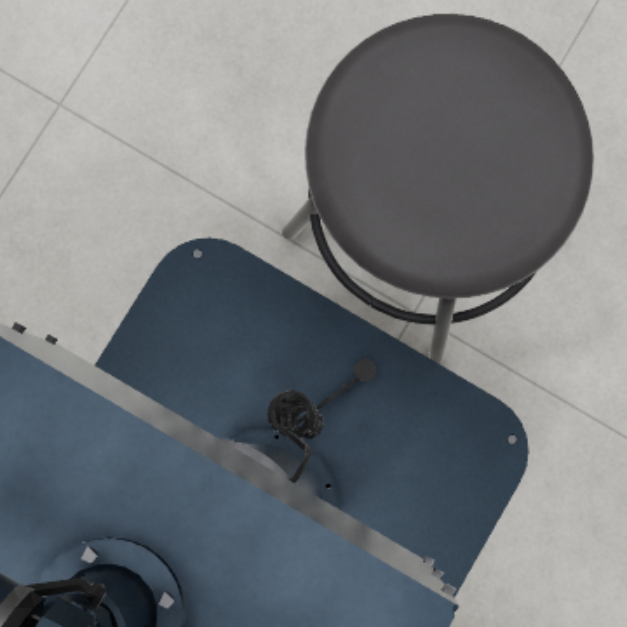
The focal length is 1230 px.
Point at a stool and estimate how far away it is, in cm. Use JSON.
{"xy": [415, 128], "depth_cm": 135.0}
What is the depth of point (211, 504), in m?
0.56
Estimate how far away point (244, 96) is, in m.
1.81
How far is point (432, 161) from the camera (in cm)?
134.8
